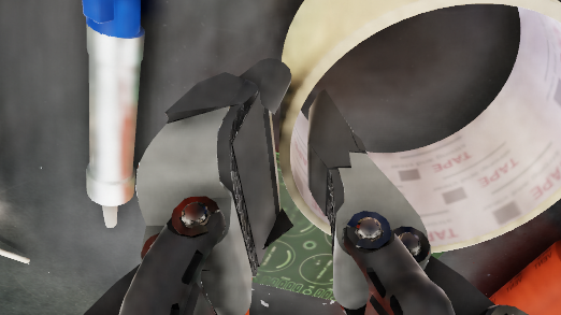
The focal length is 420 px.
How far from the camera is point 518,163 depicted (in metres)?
0.137

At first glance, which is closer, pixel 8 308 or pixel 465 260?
pixel 465 260

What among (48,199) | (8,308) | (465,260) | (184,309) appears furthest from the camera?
(8,308)

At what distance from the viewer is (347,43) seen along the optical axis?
9.4 centimetres

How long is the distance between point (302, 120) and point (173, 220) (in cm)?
8.9

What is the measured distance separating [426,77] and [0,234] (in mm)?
237

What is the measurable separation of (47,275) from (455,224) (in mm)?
240

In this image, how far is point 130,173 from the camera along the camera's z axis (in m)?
0.193

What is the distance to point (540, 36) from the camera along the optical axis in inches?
4.97

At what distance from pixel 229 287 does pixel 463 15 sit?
0.129 meters

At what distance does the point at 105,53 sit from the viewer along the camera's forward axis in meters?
0.148

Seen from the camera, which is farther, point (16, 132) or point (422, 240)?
point (16, 132)

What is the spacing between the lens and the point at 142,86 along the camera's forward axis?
0.177 metres

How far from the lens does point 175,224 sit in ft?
0.257

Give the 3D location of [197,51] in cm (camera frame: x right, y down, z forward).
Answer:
(-3.2, -4.2, 16.6)

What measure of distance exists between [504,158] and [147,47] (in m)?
0.139

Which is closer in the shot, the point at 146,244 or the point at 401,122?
the point at 146,244

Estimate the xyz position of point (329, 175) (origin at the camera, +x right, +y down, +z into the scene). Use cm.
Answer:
(1.3, 0.5, 10.6)

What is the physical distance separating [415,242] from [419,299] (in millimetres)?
23

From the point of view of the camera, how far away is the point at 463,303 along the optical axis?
8.4cm

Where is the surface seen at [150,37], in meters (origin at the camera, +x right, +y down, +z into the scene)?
(-0.049, -0.046, 0.163)

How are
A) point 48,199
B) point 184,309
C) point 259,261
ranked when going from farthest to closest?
point 48,199, point 259,261, point 184,309

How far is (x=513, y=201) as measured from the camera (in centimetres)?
13.2
